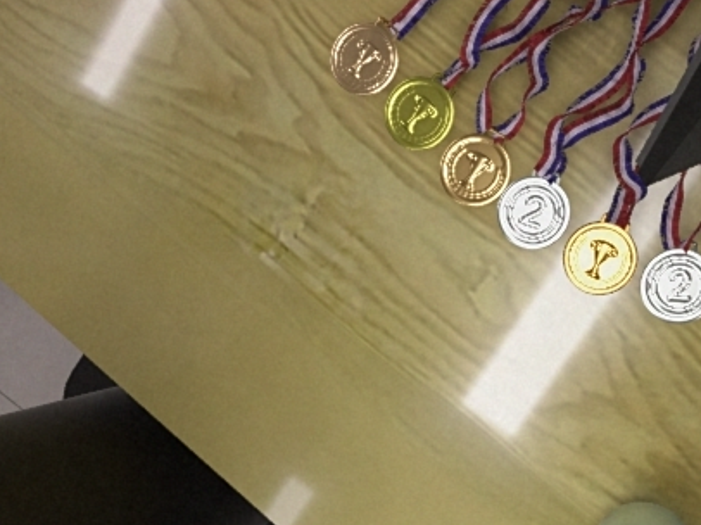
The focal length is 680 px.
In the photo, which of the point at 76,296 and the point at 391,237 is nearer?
the point at 391,237

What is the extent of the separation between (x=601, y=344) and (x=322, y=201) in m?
0.169

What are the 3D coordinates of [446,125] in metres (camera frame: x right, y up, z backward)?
(0.051, 0.071, -0.356)

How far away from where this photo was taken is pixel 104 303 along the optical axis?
1.400 ft

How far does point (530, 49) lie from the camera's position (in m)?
0.339

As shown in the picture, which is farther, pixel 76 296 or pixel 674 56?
pixel 76 296

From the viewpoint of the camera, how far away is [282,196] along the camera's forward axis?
1.279 feet

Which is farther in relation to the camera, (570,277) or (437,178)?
(437,178)

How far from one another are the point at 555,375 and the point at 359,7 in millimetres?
221

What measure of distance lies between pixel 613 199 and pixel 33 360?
1276 millimetres

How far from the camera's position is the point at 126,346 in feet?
1.383

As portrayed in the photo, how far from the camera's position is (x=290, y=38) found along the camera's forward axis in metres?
0.389

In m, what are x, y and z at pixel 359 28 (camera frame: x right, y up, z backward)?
(0.007, 0.123, -0.373)

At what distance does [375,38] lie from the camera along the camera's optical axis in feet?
1.213

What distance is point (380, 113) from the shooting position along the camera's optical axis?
371 millimetres

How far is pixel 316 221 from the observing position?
0.383 m

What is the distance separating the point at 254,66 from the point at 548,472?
10.72 inches
